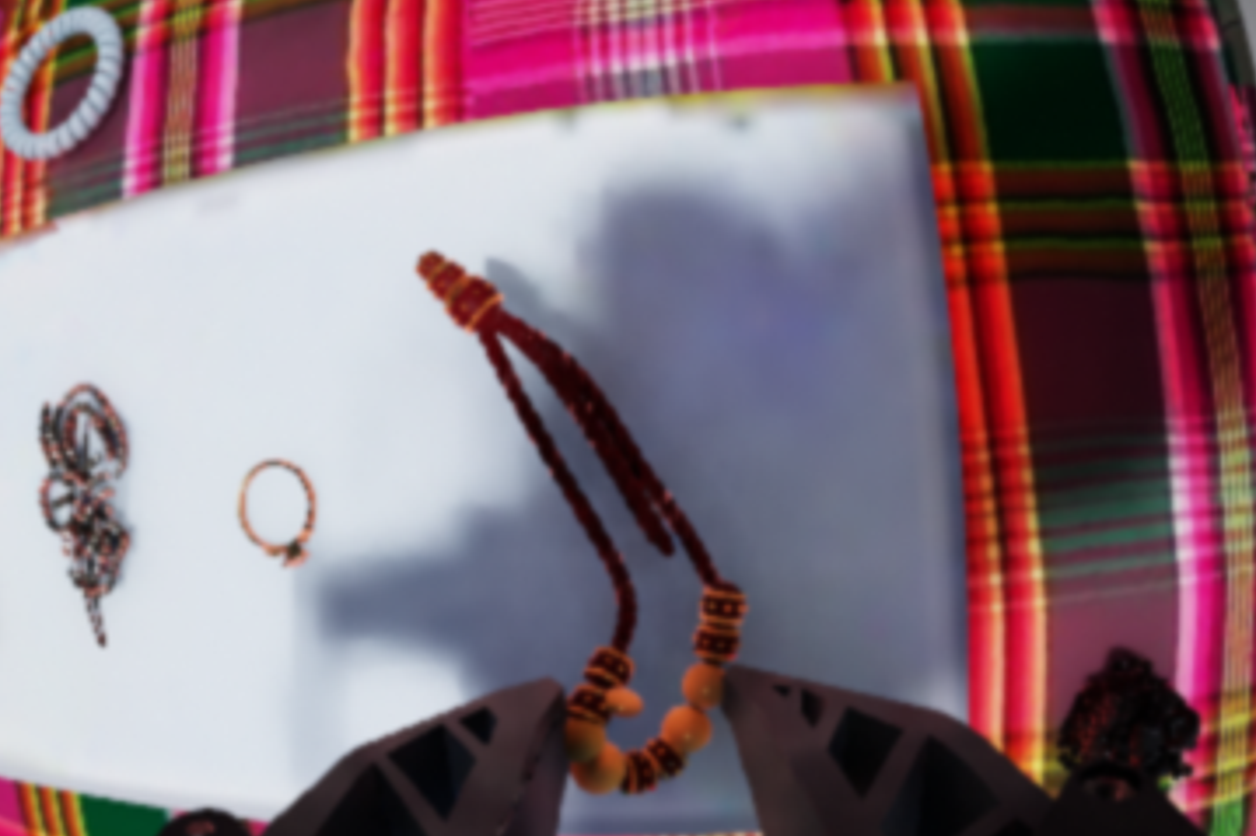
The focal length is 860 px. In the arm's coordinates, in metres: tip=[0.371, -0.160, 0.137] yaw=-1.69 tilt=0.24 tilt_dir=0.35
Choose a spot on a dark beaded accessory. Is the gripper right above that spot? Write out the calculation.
Dark beaded accessory: at (1163, 725)
Where the gripper would land: (665, 646)
Error right in the picture ~ 0.107 m
Error up in the picture ~ -0.027 m
Picture right, in the arm's axes = (cos(yaw), sin(yaw)) = (cos(-1.69), sin(-1.69)) = (-0.119, -0.993)
Picture up, in the arm's axes = (-sin(yaw), cos(yaw)) = (0.993, -0.119)
Move = error right * picture right + error up * picture up = 0.107 * (-0.119, -0.993) + (-0.027) * (0.993, -0.119) = (-0.040, -0.103) m
Goal = tip + move = (0.371, -0.160) + (-0.040, -0.103) = (0.331, -0.263) m
Length of the move = sqrt((-0.040)**2 + (-0.103)**2) = 0.110 m
Lined up (within 0.02 m)? 0.110 >= 0.02, so no
